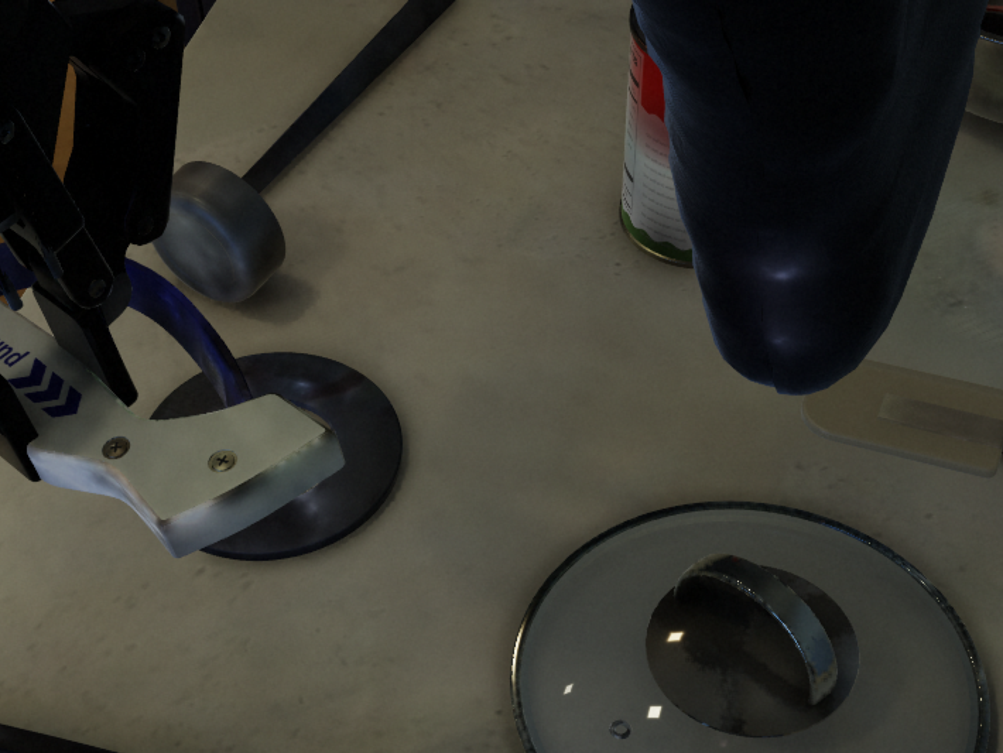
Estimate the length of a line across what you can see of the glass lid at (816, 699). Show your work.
Physical size: about 17.6 cm
Edge pixels: (509, 699), (988, 699)
Size in the image = 988 - 509 = 479 px
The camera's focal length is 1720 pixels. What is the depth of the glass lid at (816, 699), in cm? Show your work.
Depth = focal length * physical size / size in the image = 1720 * 17.6 / 479 = 63.2 cm
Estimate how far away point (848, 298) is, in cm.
29.5
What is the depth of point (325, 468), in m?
0.425
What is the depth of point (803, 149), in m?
0.240
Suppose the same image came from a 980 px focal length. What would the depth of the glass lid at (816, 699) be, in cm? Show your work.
Depth = focal length * physical size / size in the image = 980 * 17.6 / 479 = 36.0 cm
